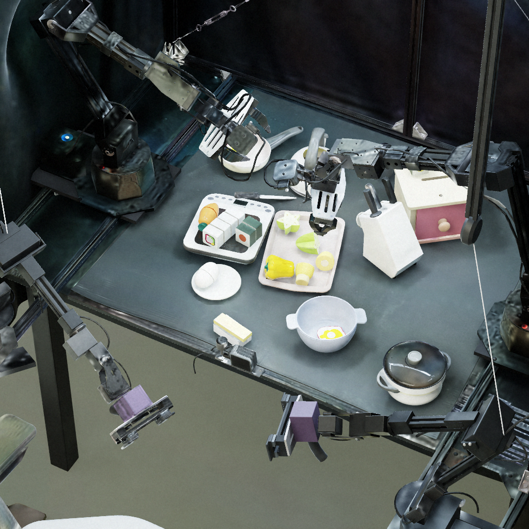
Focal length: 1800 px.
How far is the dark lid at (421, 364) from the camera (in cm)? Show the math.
Physical span ≈ 12.1 cm
Edge pixels: (382, 364), (447, 364)
Apparent span = 447 − 382 = 65 px
Distance from the camera = focal length × physical span / apparent span = 1800 × 12.1 / 65 = 335.1 cm
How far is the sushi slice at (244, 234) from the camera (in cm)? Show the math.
Physical span ≈ 4.7 cm
Edge pixels: (235, 229), (255, 240)
Apparent span = √((255 − 235)² + (240 − 229)²) = 23 px
Distance from the camera = focal length × physical span / apparent span = 1800 × 4.7 / 23 = 367.8 cm
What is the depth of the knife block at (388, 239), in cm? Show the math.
Physical span ≈ 11.5 cm
Edge pixels: (363, 250), (413, 229)
Apparent span = √((413 − 363)² + (250 − 229)²) = 54 px
Distance from the camera = focal length × physical span / apparent span = 1800 × 11.5 / 54 = 383.3 cm
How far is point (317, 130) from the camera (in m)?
3.78
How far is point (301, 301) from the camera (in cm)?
360.7
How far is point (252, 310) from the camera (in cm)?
359.0
